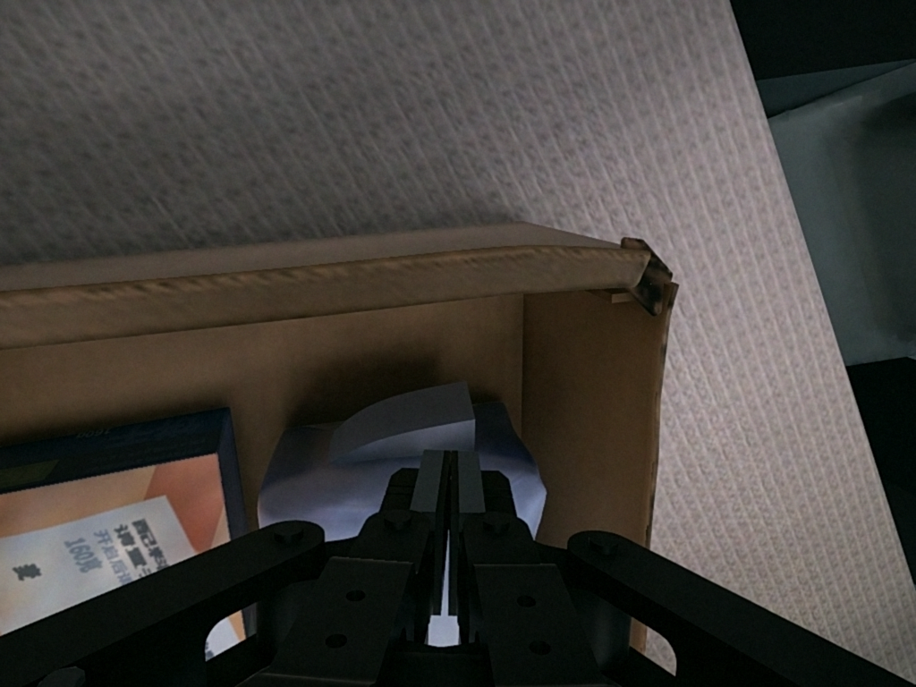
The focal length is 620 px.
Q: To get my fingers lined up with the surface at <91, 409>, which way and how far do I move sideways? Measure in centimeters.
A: That's 14.7 centimeters left.
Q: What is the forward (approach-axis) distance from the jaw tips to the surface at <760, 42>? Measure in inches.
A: Around 11.0 inches forward.
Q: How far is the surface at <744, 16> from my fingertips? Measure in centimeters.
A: I estimate 38.7 centimeters.
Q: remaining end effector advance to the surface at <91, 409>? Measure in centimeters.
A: 9.8 centimeters along the approach axis.
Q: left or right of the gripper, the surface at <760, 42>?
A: It's right for the surface at <760, 42>.
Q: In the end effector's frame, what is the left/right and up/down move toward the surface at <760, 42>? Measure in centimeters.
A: It's 18.9 centimeters right and 17.9 centimeters up in the gripper's frame.
